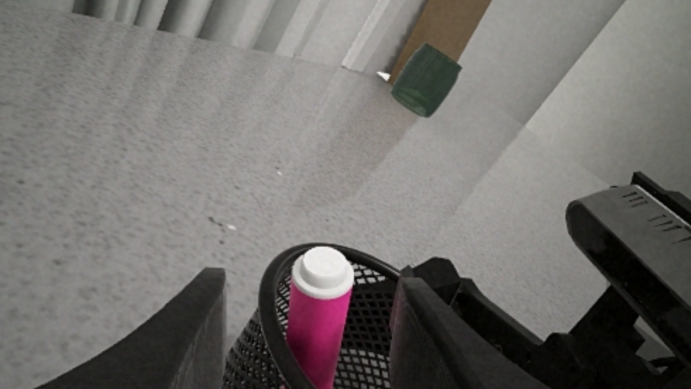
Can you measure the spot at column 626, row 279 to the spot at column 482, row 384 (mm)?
Just about 129 millimeters.
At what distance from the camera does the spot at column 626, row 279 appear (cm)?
17.9 centimeters.
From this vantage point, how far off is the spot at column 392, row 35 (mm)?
Depth: 1149 millimeters.
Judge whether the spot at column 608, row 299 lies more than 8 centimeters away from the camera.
yes
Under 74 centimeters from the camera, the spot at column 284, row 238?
yes
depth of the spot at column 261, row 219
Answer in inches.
It's 15.0 inches away.
